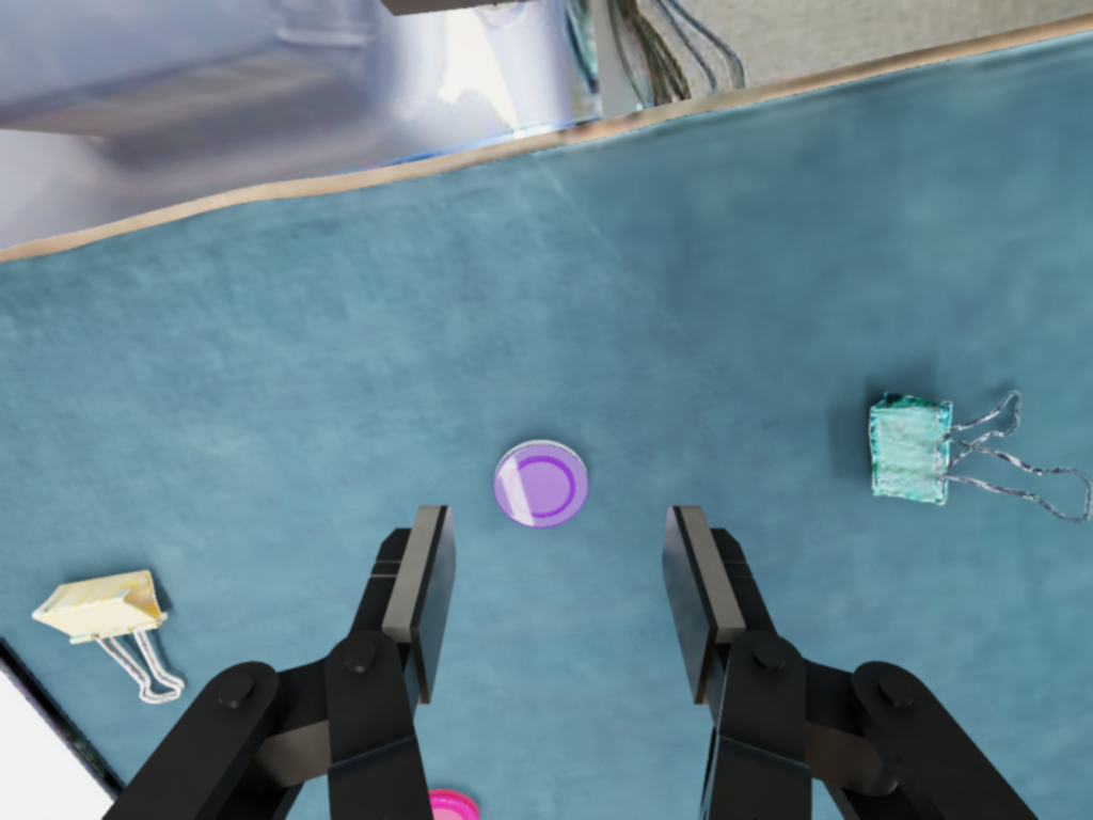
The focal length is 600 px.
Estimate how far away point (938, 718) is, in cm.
9.1
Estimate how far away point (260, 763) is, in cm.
9.6
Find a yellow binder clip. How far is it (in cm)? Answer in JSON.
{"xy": [131, 594], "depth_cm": 21.1}
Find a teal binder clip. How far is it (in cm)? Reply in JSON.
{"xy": [919, 462], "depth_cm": 18.2}
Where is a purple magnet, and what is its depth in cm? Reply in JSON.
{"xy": [553, 497], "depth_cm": 19.3}
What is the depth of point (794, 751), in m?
0.087
